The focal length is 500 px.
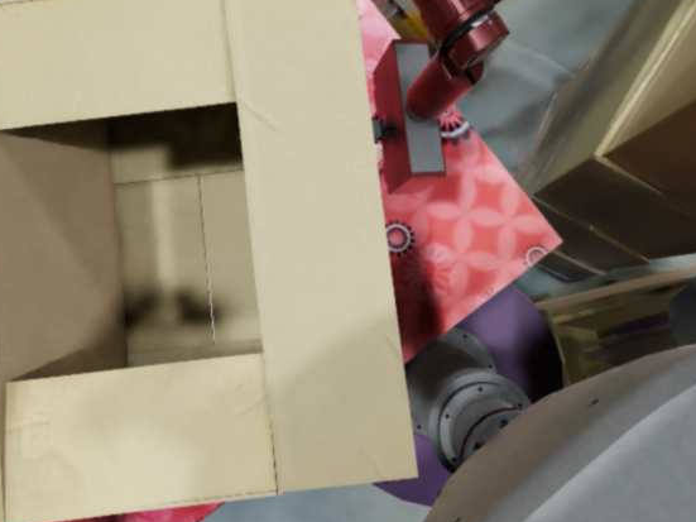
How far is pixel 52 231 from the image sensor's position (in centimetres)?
58.3

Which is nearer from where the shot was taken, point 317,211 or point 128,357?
point 317,211

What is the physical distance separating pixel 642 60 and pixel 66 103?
797mm

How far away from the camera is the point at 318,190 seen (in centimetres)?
46.4

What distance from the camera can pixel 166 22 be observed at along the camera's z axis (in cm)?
49.5

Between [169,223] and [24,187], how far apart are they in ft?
0.69

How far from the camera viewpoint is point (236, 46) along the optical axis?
484 mm

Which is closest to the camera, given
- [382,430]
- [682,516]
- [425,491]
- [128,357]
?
[682,516]

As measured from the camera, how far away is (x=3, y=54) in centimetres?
50.2

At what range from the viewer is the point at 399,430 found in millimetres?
444

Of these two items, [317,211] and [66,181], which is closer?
[317,211]

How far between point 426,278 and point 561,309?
2.053ft

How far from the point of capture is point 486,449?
382mm

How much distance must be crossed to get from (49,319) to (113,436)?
174 millimetres

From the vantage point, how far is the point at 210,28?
0.49 meters

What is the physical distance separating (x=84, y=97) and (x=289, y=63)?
0.682 feet

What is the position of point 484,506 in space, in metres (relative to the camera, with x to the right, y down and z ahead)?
(0.069, 0.123, 0.250)

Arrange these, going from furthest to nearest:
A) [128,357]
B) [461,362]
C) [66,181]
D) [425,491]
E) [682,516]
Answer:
[425,491], [461,362], [128,357], [66,181], [682,516]

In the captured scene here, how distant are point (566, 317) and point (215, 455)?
0.97 meters

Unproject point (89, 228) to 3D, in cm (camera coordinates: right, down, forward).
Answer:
(-33.5, -4.3, 65.8)

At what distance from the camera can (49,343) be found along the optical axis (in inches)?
21.88

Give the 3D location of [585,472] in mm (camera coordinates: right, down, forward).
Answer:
(107, 94, 221)

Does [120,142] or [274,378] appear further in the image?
[120,142]
